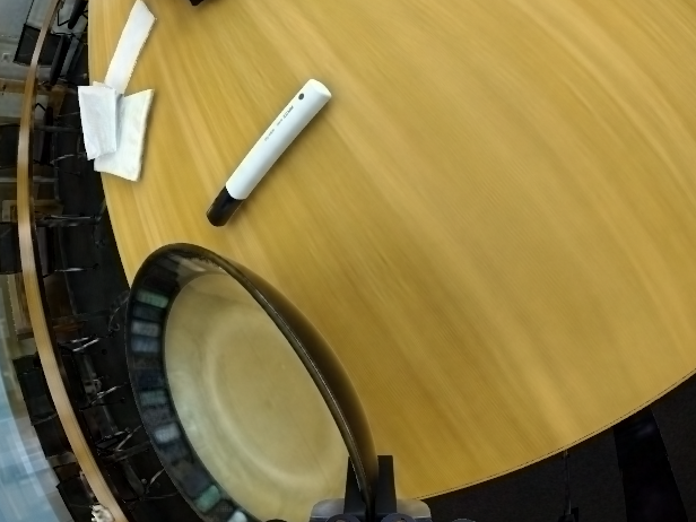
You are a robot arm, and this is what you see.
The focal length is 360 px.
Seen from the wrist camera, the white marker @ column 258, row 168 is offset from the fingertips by 83 millimetres left.
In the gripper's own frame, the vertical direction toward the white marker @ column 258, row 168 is up.
